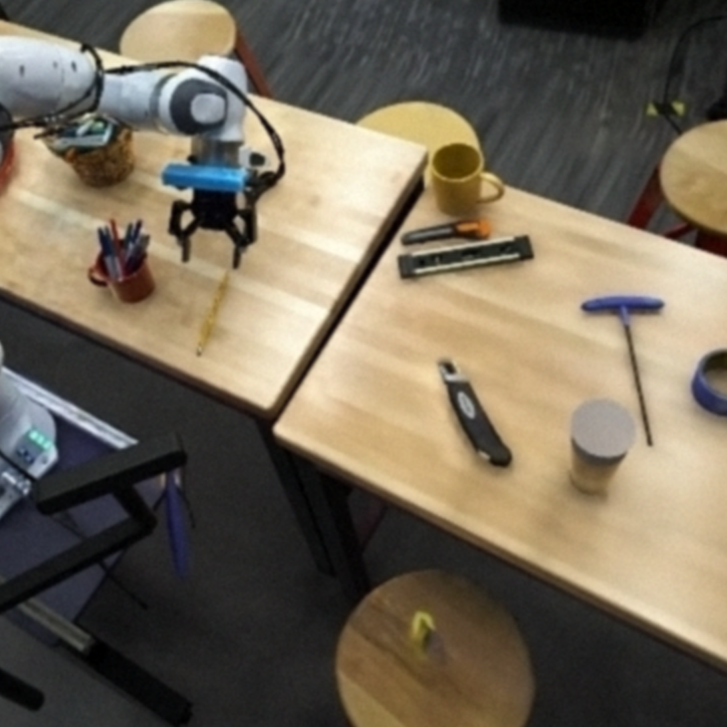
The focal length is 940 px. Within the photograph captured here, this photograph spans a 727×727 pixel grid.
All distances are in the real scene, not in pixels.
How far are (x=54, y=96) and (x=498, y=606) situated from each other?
108.1cm

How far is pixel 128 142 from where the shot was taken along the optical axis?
171.0 centimetres

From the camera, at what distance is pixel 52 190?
177.0 cm

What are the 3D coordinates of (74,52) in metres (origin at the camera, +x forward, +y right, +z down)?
(1.212, -0.389, -0.419)

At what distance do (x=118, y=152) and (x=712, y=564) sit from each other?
3.873 feet

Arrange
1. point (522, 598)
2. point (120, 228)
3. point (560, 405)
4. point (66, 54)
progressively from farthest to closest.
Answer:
point (522, 598), point (120, 228), point (560, 405), point (66, 54)

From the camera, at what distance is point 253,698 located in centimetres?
219.9

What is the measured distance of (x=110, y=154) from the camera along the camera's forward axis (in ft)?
5.519

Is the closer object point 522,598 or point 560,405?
point 560,405

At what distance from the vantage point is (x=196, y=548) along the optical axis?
7.805ft

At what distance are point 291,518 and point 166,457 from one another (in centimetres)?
140.3

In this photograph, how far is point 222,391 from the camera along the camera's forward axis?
5.010 ft

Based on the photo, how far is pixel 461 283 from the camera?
5.180 ft

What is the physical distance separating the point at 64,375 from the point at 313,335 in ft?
4.436

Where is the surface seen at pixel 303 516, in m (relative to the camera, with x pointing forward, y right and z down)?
(1.977, -0.126, 0.314)

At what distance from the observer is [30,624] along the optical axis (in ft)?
4.748

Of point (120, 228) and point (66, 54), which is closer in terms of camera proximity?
point (66, 54)
